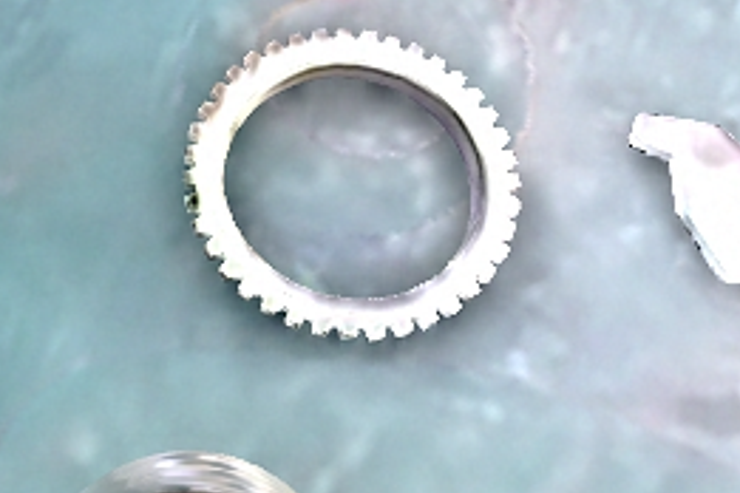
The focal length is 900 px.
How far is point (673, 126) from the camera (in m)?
0.230
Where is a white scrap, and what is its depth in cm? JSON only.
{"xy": [704, 157], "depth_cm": 22.7}
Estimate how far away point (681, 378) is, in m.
0.211
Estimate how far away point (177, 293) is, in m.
0.210
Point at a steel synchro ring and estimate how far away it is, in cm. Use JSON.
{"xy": [375, 310], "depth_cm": 20.2}
